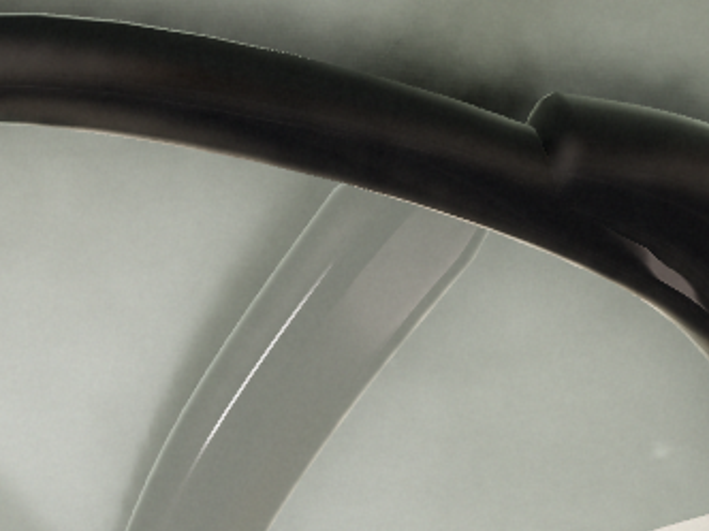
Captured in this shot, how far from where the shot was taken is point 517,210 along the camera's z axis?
0.298ft

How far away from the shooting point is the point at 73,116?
87mm

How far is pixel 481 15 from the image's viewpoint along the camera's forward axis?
9.5 centimetres

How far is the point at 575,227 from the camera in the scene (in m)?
0.092

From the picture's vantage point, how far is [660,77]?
97 mm
